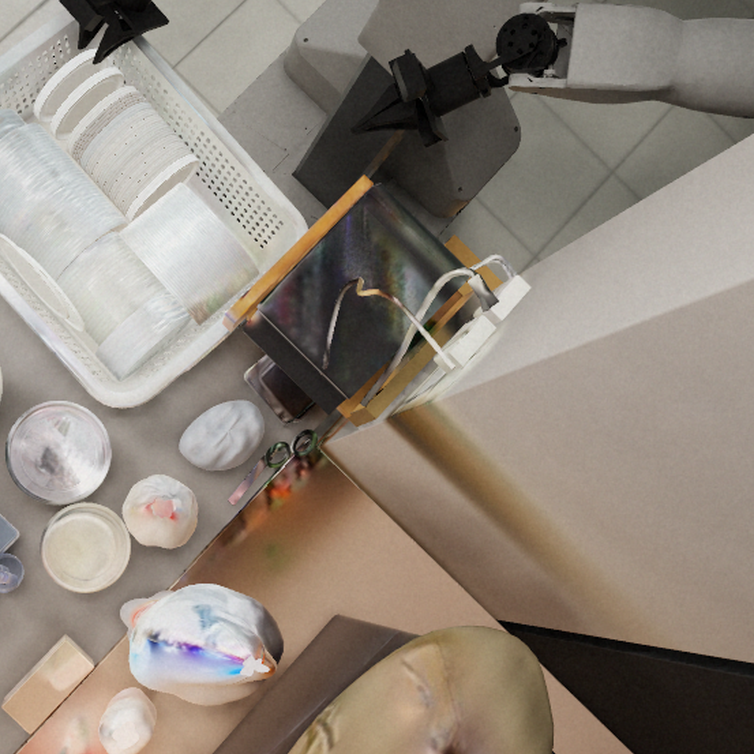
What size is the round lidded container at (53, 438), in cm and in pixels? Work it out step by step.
True size ≈ 13.1 cm
Opposite edges: (5, 453), (111, 453)
Apparent size = 111 − 5 = 106 px
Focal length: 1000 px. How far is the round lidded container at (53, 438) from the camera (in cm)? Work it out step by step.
Distance from the camera = focal length × true size / apparent size = 1000 × 13.1 / 106 = 123.6 cm
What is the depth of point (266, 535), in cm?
133.9
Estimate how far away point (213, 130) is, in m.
1.283
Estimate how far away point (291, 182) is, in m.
2.052
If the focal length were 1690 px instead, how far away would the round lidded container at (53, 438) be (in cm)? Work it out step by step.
Distance from the camera = focal length × true size / apparent size = 1690 × 13.1 / 106 = 208.9 cm
